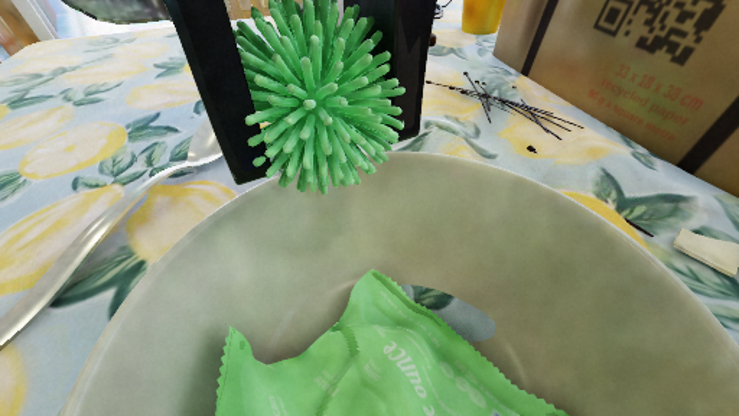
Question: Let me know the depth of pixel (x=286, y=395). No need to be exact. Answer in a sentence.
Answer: Relative to the camera, pixel (x=286, y=395) sits at a depth of 4 inches.

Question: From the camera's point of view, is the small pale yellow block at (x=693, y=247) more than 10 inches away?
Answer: no

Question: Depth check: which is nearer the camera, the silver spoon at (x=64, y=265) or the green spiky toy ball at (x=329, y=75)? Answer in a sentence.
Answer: When the silver spoon at (x=64, y=265) and the green spiky toy ball at (x=329, y=75) are compared by distance to the camera, the closer is the green spiky toy ball.

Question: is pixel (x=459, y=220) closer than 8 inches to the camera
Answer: yes

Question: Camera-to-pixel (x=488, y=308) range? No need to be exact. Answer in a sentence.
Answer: Pixel (x=488, y=308) has a depth from the camera of 5 inches.

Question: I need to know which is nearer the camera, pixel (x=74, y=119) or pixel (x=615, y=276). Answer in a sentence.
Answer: Weighing pixel (x=74, y=119) against pixel (x=615, y=276) for camera distance, the nearer is pixel (x=615, y=276).

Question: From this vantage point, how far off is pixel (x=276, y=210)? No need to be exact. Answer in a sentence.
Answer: Seen from the camera, pixel (x=276, y=210) lies at a depth of 5 inches.

